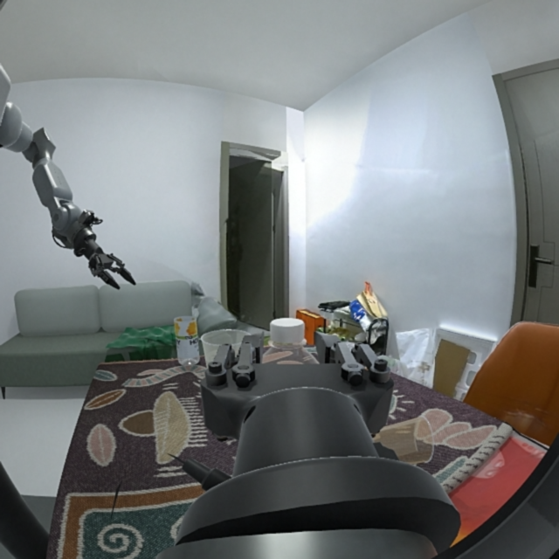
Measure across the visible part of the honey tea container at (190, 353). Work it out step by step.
Physical span: about 5.6 cm
Opposite edges: (176, 341), (198, 339)
Apparent span = sqrt((198 - 176)^2 + (341 - 339)^2) = 22 px
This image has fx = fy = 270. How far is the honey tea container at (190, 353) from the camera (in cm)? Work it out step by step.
Distance from the camera = focal length * physical span / apparent span = 270 * 5.6 / 22 = 68.7 cm
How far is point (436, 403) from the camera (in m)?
0.439
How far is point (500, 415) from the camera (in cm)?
44.6
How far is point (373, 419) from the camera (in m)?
0.106
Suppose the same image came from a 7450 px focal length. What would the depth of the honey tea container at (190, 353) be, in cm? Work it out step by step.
Distance from the camera = focal length * physical span / apparent span = 7450 * 5.6 / 22 = 1896.4 cm
